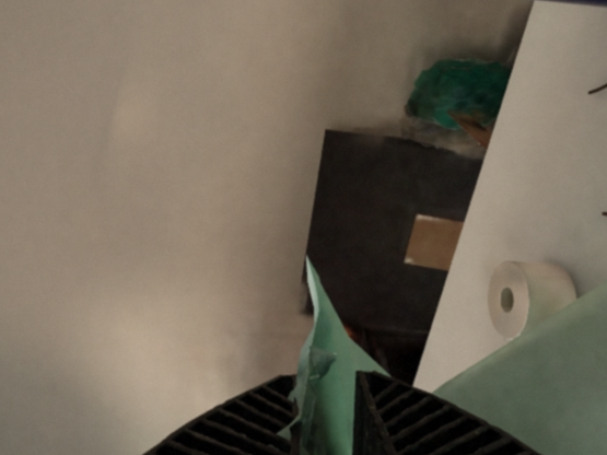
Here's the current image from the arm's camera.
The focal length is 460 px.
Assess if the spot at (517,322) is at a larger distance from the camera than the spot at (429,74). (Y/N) N.
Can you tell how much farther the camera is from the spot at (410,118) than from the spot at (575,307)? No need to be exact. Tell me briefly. 136 centimeters.
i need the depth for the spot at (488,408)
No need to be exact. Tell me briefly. About 28 centimeters.
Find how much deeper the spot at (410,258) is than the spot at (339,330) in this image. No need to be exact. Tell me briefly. That's about 158 centimeters.
